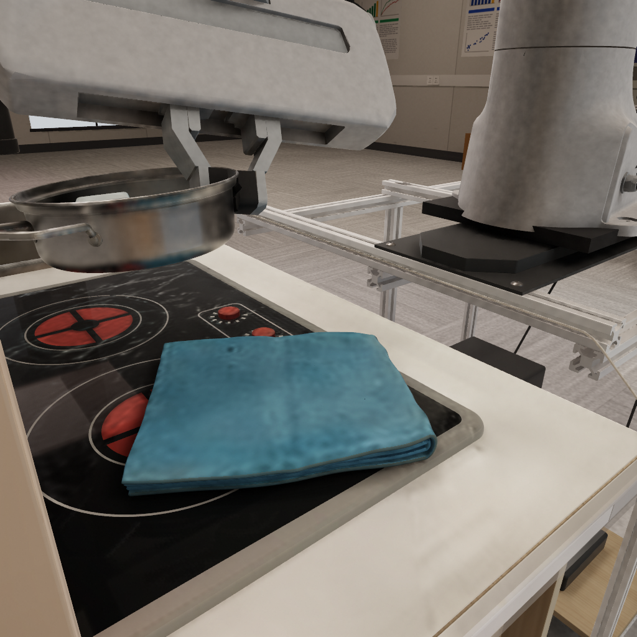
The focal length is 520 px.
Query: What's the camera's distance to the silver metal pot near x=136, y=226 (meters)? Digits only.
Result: 0.206
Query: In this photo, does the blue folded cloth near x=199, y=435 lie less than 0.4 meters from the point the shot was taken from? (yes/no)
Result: yes
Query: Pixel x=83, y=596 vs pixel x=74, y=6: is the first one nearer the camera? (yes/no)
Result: yes
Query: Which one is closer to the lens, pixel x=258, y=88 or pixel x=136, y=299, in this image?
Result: pixel x=258, y=88
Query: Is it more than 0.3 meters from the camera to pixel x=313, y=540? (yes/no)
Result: no
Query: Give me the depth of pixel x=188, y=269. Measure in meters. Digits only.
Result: 0.385
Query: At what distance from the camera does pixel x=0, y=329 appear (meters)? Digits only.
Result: 0.291
